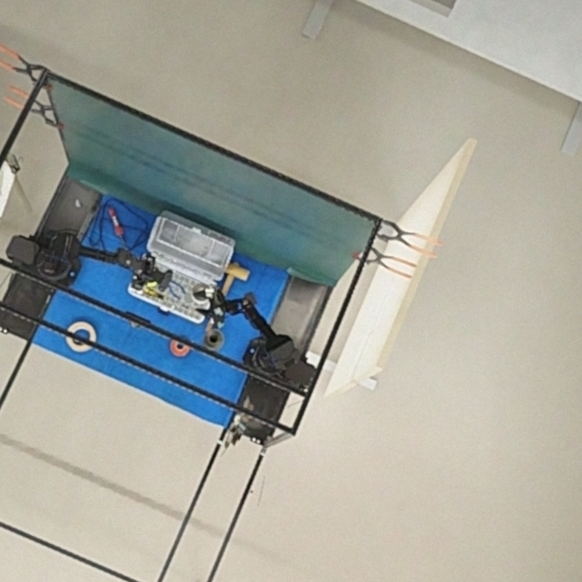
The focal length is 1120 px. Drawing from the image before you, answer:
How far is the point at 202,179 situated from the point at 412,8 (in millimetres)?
1486

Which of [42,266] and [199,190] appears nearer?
[199,190]

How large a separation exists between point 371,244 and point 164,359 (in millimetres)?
1238

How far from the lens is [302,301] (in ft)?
14.910

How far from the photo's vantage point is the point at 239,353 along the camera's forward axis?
4.478m

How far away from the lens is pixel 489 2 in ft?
16.012

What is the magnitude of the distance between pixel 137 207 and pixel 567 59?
1973 millimetres

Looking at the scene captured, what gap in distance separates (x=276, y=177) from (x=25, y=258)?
1306 mm

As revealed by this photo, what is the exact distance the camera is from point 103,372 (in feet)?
14.458

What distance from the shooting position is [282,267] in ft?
14.920

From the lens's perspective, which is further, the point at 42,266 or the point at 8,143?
the point at 42,266

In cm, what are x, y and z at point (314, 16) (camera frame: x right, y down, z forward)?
(11.5, -135.1, 551.6)

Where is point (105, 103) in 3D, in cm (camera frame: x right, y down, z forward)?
(-59.0, -59.8, 356.0)

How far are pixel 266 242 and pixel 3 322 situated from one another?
1.085 m

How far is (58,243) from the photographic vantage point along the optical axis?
4.011 m

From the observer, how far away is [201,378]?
14.581 ft

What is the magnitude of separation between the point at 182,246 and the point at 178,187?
14.07 inches

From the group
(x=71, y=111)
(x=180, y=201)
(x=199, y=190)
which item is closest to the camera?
(x=71, y=111)

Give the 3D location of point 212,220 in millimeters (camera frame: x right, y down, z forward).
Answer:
(-312, -278, 4431)

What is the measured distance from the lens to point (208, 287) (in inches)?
169.18

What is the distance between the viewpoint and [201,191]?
408.3cm

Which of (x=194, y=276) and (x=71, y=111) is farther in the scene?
(x=194, y=276)

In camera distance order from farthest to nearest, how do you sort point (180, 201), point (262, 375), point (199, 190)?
point (180, 201) > point (199, 190) > point (262, 375)
